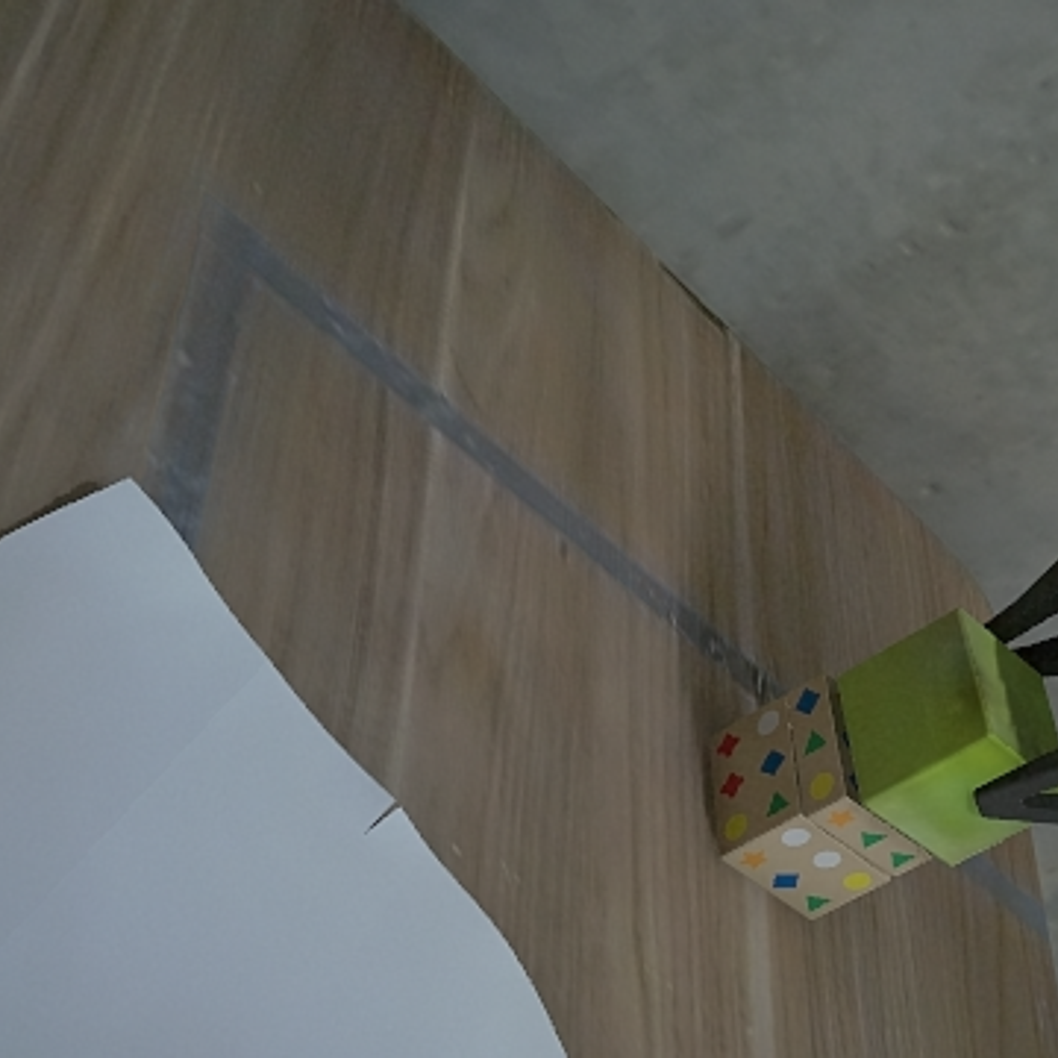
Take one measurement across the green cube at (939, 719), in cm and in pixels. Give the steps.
True size ≈ 7.8 cm
Edges: (896, 643), (1007, 837)
Apparent size = √((1007 - 896)² + (837 - 643)²) = 224 px
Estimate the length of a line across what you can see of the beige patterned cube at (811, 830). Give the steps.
True size ≈ 7.4 cm
Edges: (749, 717), (849, 899)
Apparent size = √((849 - 749)² + (899 - 717)²) = 208 px
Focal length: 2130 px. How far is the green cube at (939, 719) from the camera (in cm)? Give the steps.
Depth = focal length · true size / apparent size = 2130 · 7.8 / 224 = 74.2 cm
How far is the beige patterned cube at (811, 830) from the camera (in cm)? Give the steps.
Depth = focal length · true size / apparent size = 2130 · 7.4 / 208 = 75.8 cm
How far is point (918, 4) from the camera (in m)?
0.899
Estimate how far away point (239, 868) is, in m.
0.533
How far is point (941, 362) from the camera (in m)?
1.026
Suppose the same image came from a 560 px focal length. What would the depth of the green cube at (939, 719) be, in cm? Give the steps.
Depth = focal length · true size / apparent size = 560 · 7.8 / 224 = 19.5 cm
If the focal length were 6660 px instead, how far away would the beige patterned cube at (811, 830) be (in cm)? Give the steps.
Depth = focal length · true size / apparent size = 6660 · 7.4 / 208 = 236.9 cm
